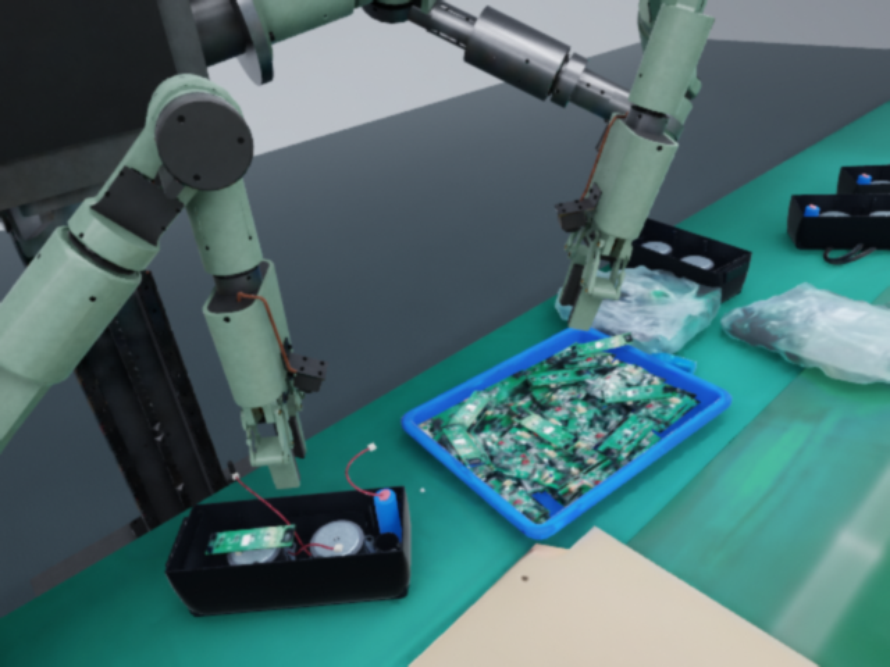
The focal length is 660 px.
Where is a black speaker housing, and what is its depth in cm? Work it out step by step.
Pixel: (360, 562)
Edges: (175, 540), (409, 519)
Span in the image = sqrt((409 - 175)**2 + (540 - 519)**2) = 235 px
Real span ~ 23.0 cm
Depth = focal length * real span / span in the image = 660 * 23.0 / 235 = 64.6 cm
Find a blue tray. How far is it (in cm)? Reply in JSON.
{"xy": [689, 425], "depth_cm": 76.7}
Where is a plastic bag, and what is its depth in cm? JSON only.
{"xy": [825, 316], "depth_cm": 90.4}
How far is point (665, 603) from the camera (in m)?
0.594
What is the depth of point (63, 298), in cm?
43.3
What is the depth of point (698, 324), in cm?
94.6
